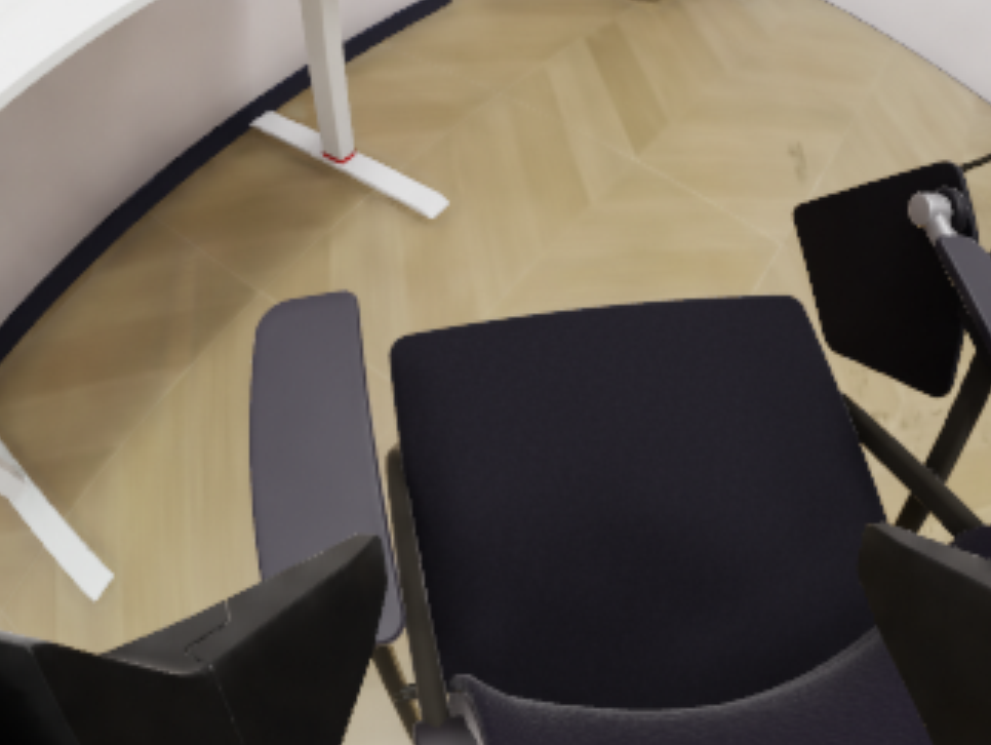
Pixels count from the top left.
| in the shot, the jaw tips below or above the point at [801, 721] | Above |
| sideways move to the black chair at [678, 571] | Right 82 millimeters |
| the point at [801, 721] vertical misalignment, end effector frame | Down 183 millimeters |
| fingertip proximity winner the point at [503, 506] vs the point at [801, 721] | The point at [801, 721] |
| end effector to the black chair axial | 366 millimeters |
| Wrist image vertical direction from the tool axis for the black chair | Down |
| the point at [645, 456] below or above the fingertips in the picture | Above |
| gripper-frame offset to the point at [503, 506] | Left 65 millimeters; down 170 millimeters; forward 387 millimeters |
